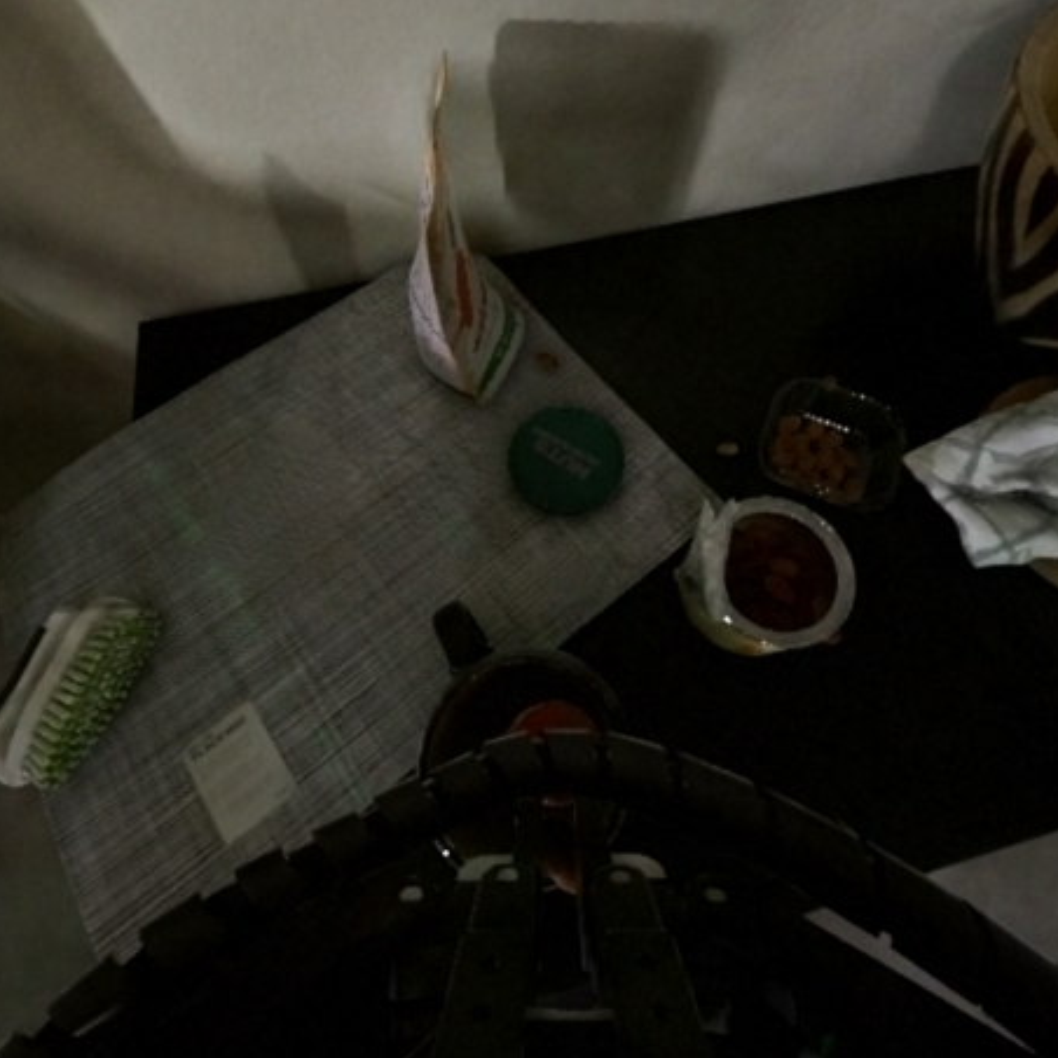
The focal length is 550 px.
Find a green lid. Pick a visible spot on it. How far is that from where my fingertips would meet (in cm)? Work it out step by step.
Where the fingertips would meet: at (560, 835), depth ≈ 15.7 cm
Green lid: at (576, 466), depth ≈ 39.9 cm
Forward = object depth − fingertip depth = 39.9 − 15.7 = 24.2 cm
Right of the fingertips ≈ 1.8 cm
Down from the fingertips ≈ -10.4 cm
Distance = √(forward² + right² + down²) = √(24.2² + 1.8² + (-10.4)²) = 26.4 cm
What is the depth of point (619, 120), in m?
0.410
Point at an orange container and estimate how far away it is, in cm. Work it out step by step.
Position in the image: (703, 567)
Edges: (674, 575), (854, 575)
Size in the image = 854 − 674 = 180 px
Physical size ≈ 10.1 cm
Depth = focal length × physical size ÷ size in the image = 550 × 10.1 ÷ 180 = 30.9 cm
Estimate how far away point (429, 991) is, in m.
0.103
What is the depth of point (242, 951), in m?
0.297
